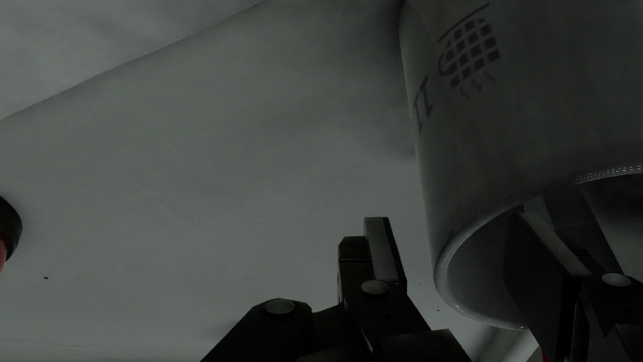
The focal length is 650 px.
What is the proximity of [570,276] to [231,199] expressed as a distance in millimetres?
193

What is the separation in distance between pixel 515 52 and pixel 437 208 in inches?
1.68

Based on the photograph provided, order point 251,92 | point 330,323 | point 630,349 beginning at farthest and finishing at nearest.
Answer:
point 251,92, point 330,323, point 630,349

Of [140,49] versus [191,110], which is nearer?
[140,49]

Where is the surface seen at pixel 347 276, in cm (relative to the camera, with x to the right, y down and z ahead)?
(0.6, 2.1, 14.2)

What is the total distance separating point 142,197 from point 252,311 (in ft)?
0.63

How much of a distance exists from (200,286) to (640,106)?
276 millimetres

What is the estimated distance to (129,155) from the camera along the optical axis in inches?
10.79

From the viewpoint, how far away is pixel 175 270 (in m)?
0.35

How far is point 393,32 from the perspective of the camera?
22.5 centimetres

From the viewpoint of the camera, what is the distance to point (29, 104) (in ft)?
0.78

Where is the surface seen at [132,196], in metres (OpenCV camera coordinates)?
(-0.086, 0.007, 0.297)

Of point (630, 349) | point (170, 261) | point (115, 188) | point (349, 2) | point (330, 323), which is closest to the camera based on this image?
point (630, 349)

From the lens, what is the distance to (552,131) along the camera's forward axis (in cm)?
14.2

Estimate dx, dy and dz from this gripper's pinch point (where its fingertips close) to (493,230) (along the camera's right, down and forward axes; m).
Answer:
(0.023, -0.003, 0.038)

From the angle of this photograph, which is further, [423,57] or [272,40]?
[272,40]

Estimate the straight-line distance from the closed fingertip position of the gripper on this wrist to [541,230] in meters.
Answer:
0.03

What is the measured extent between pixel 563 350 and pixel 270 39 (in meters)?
0.14

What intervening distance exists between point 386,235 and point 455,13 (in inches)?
2.69

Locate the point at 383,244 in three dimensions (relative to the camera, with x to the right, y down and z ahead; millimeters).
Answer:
(14, 14, 149)

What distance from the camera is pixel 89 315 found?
39.4cm

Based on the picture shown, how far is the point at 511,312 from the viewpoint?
0.19 metres

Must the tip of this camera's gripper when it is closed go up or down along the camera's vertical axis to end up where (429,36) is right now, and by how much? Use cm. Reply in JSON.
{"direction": "up", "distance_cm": 6.0}

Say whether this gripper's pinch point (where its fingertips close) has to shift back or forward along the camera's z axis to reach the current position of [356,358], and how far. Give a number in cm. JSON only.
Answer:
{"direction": "back", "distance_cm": 5.2}

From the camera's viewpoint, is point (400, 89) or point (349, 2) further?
point (400, 89)

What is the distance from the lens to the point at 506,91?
154 mm

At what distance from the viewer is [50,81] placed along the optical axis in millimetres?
232
